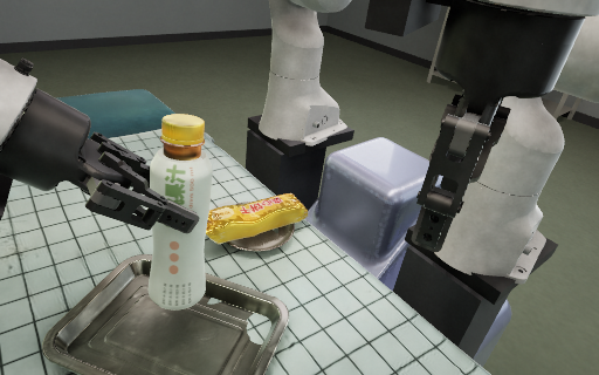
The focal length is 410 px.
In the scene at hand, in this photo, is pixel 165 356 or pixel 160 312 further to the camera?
pixel 160 312

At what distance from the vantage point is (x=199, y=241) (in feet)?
1.416

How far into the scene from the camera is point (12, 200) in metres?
0.670

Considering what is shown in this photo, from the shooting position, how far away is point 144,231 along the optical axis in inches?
25.46

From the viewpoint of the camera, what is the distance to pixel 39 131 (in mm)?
313

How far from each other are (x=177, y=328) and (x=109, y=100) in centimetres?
76.5

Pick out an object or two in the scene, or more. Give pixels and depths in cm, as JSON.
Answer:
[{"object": "white bottle", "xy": [176, 251], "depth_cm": 42.0}, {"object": "gold snack packet", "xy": [254, 223], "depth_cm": 61.2}]

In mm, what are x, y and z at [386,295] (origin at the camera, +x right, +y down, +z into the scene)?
(125, 155, 587)

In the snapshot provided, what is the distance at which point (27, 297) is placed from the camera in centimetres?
51.7

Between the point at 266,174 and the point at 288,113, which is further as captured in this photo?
the point at 266,174

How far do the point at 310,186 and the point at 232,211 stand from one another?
0.449 metres

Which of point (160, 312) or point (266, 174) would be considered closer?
point (160, 312)

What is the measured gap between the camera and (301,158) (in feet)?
3.168

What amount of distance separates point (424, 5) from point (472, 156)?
0.106 meters

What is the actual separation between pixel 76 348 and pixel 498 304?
25.44 inches

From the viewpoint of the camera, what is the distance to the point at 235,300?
21.31 inches

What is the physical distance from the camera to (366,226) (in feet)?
2.783

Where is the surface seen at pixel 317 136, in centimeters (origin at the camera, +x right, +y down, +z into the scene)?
(4.2, -11.8, 95.2)
